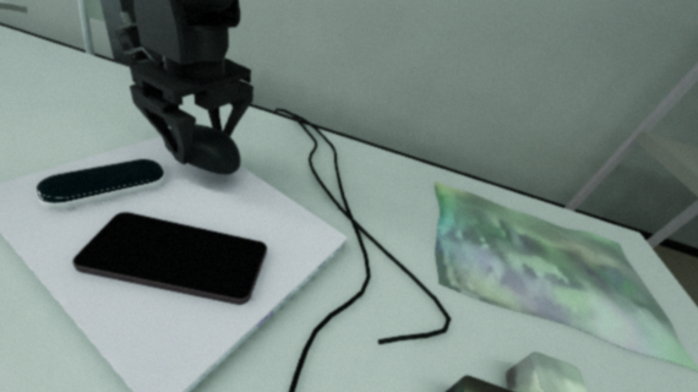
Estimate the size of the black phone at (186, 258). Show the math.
Actual size ≈ 15.8 cm
Edge pixels: (92, 239), (258, 274)
Size in pixels = √((258 - 92)² + (274 - 239)²) = 170 px
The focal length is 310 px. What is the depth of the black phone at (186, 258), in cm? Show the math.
Depth = focal length × actual size / size in pixels = 310 × 15.8 / 170 = 28.8 cm
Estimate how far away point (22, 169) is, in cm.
37.9
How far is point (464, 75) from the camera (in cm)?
171.2
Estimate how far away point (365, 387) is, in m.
0.28
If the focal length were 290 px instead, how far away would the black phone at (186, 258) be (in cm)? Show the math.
Depth = focal length × actual size / size in pixels = 290 × 15.8 / 170 = 27.0 cm
